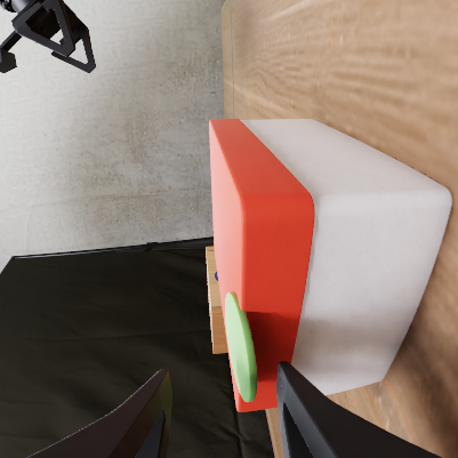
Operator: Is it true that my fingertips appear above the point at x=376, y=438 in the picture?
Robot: yes
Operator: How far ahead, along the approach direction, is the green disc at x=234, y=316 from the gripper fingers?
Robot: 1.2 centimetres
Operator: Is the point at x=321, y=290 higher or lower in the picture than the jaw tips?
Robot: higher
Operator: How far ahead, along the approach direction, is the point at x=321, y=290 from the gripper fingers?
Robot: 1.0 centimetres
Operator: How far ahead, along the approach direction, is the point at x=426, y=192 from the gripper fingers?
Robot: 1.0 centimetres
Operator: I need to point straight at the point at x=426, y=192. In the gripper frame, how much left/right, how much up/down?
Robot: right by 7.0 centimetres and up by 6.6 centimetres
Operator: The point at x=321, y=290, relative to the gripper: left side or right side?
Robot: right
